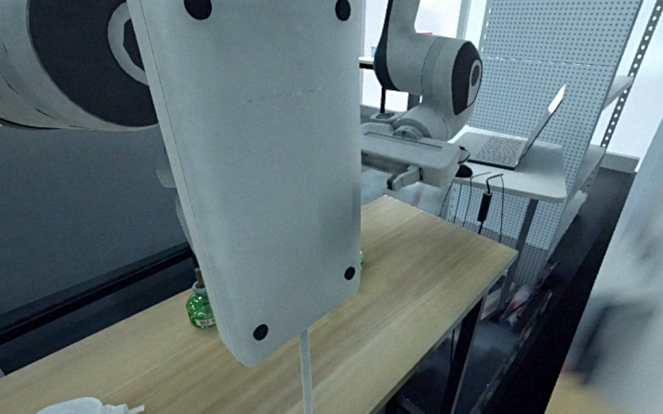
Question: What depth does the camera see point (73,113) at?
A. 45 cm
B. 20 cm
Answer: B. 20 cm

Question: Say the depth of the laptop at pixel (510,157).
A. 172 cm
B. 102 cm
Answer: B. 102 cm

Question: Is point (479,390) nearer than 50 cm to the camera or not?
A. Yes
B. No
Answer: B. No

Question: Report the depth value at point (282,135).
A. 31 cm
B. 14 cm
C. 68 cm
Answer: B. 14 cm

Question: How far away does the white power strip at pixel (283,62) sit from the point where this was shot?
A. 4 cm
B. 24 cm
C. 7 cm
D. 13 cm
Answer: D. 13 cm

